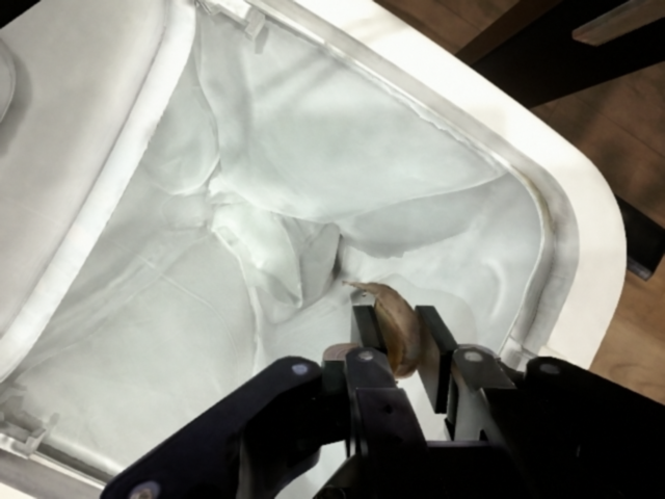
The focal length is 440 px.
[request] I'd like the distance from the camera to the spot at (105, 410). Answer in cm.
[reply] 26.4cm
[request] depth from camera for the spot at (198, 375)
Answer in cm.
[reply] 30.7cm
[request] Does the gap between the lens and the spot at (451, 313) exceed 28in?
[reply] No
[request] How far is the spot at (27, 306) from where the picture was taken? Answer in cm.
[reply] 26.2cm
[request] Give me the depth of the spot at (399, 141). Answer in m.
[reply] 0.270m
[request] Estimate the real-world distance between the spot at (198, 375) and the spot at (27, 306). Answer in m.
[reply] 0.113m
